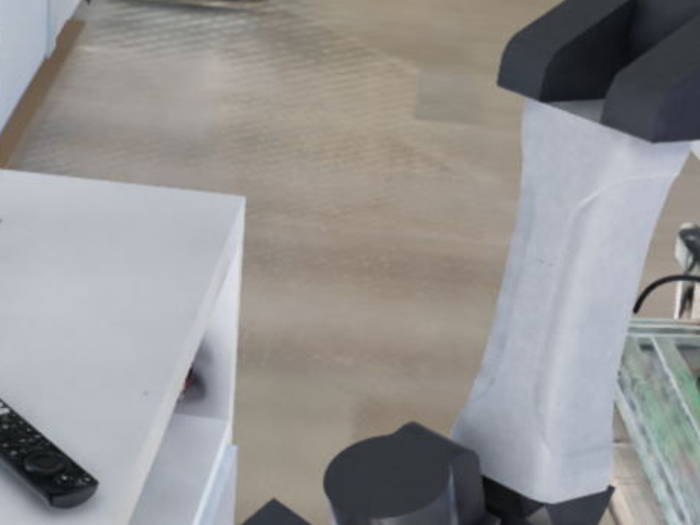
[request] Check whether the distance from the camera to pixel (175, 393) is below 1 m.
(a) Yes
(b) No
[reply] (b)
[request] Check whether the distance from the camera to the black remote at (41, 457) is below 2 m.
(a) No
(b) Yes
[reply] (b)
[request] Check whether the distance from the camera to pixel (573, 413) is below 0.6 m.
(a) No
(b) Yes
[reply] (a)
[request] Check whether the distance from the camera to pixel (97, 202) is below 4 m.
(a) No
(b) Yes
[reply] (b)
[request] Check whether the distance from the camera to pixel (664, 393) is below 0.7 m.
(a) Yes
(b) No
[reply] (b)
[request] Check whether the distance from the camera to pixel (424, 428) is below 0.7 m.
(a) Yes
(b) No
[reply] (b)
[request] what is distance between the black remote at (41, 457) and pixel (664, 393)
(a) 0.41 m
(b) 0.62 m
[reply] (a)
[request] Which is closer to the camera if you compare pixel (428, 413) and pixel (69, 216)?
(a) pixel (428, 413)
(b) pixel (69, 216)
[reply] (b)
